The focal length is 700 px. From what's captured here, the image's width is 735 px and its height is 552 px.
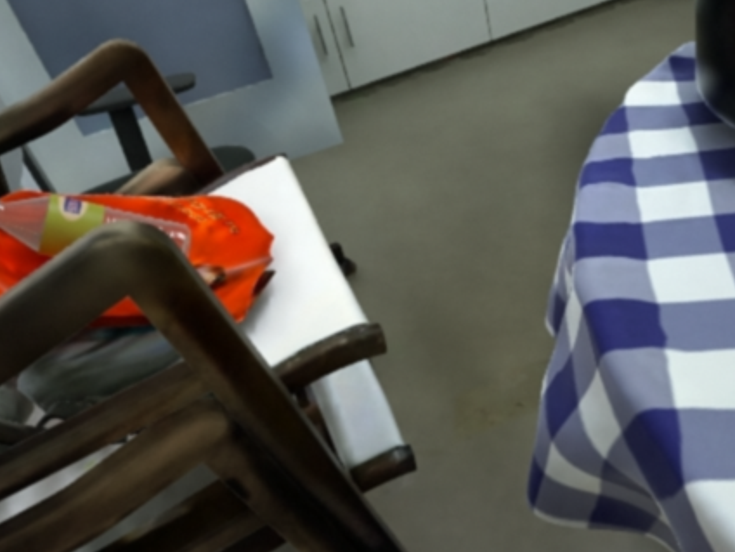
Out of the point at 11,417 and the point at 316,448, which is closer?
the point at 316,448

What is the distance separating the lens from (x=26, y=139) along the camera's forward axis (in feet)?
2.999

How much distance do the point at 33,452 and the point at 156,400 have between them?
0.305 feet

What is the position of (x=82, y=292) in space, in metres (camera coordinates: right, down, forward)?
(-0.182, 0.011, 0.484)

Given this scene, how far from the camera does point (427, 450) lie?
1.289 metres

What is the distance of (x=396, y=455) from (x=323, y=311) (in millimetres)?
164

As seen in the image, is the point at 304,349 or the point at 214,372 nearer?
the point at 214,372

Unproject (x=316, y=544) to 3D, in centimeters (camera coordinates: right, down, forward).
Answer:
(-4.6, 25.2, 66.9)

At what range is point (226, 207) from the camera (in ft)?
2.827

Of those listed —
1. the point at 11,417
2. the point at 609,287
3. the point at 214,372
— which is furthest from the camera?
the point at 11,417

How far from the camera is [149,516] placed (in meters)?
0.866

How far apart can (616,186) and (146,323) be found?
47.7cm

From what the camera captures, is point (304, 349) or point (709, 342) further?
point (304, 349)

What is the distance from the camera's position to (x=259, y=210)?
0.921 m

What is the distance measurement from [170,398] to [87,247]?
0.441ft

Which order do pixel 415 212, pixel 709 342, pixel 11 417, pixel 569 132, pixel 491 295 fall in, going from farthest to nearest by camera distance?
pixel 569 132 > pixel 415 212 > pixel 491 295 > pixel 11 417 > pixel 709 342

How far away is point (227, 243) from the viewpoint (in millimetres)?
844

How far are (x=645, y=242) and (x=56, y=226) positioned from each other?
1.964 feet

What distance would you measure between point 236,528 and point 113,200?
0.439 m

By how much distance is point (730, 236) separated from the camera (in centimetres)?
39.8

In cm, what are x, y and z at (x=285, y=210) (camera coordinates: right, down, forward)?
(-10.0, -8.1, 90.9)

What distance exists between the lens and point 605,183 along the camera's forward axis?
473mm

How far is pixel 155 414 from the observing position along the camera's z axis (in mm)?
550
